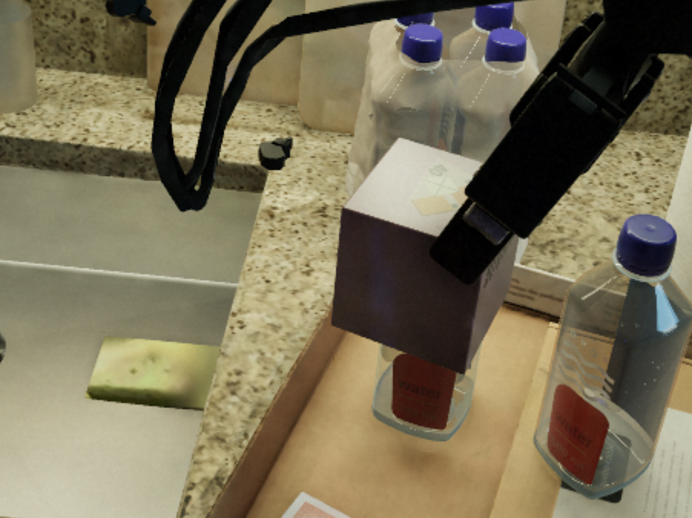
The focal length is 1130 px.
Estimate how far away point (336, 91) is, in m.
1.02
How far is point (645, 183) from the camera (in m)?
1.03
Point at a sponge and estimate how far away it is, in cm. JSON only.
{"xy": [121, 365], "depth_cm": 95.3}
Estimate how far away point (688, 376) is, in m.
0.77
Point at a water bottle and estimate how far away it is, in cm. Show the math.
Location: (606, 322)
Edge pixels: (550, 359), (671, 393)
Apparent size = sqrt((671 - 550)^2 + (393 - 359)^2) = 126 px
Real size ≈ 7.2 cm
Distance from the camera = focal length * real size / apparent size = 1130 * 7.2 / 126 = 64.6 cm
